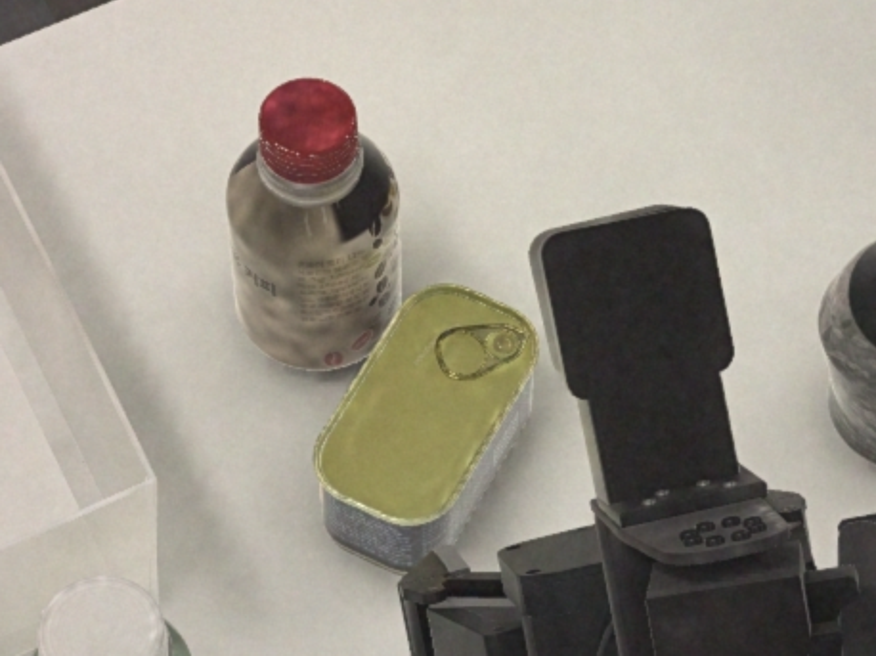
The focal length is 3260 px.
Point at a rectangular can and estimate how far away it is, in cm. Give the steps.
Position in the image: (373, 463)
Edge pixels: (349, 552), (498, 300)
Size in pixels = sqrt((498 - 349)**2 + (552 - 300)**2) = 293 px
Real size ~ 11.1 cm
Depth = focal length * real size / size in pixels = 3260 * 11.1 / 293 = 123.5 cm
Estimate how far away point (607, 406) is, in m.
0.87
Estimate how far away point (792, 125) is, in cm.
134.7
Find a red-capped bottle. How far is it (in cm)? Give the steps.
Position in the image: (335, 305)
Edge pixels: (231, 257), (399, 248)
Size in pixels = sqrt((399 - 231)**2 + (257 - 248)**2) = 168 px
Real size ~ 6.3 cm
Depth = focal length * real size / size in pixels = 3260 * 6.3 / 168 = 122.2 cm
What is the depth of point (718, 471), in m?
0.88
